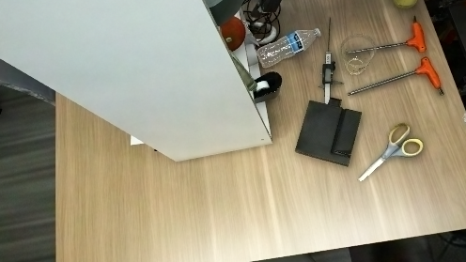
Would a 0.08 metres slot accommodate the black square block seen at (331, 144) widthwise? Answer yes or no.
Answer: No.
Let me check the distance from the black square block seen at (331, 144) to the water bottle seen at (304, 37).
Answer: 0.323 metres.
